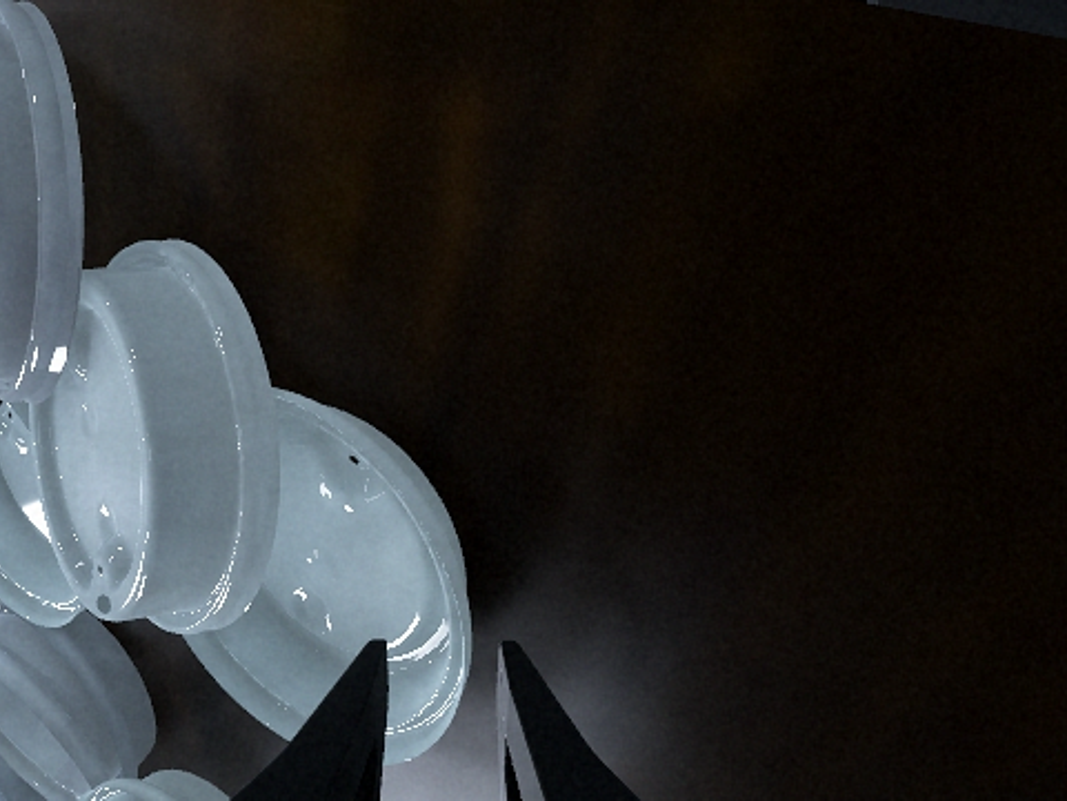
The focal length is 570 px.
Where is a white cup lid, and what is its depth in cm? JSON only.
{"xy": [134, 401], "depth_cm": 9.9}
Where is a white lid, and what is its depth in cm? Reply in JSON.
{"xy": [36, 693], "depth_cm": 17.8}
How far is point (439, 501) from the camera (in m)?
0.12
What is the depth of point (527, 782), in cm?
6.8
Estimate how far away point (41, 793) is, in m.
0.23
